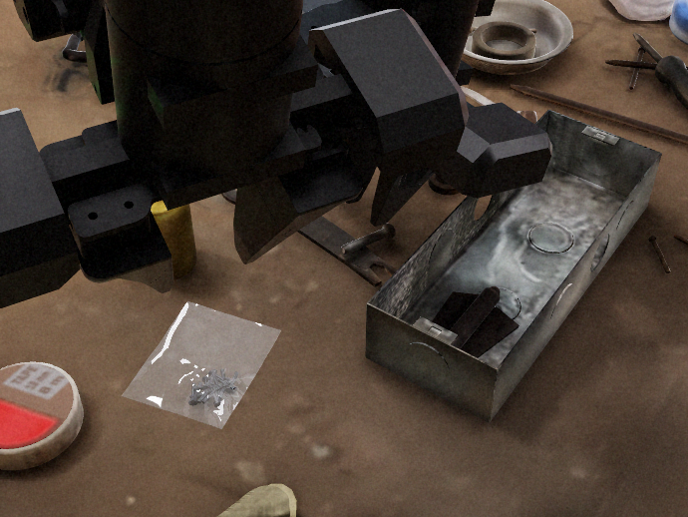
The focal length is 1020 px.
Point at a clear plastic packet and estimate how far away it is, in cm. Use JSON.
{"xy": [197, 363], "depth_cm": 55.7}
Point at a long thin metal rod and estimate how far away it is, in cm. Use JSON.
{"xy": [585, 108], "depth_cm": 73.7}
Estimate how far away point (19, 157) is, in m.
0.321
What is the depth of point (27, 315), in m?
0.587
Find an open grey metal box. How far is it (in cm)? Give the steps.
Location: (481, 252)
Edge pixels: (452, 210), (577, 302)
Apparent size = sqrt((577 - 452)^2 + (302 - 210)^2) = 155 px
Real size ≈ 9.1 cm
Distance from the camera = focal length * real size / apparent size = 1020 * 9.1 / 155 = 59.9 cm
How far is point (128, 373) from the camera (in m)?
0.558
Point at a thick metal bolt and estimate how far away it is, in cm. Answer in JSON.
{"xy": [354, 245], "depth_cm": 62.1}
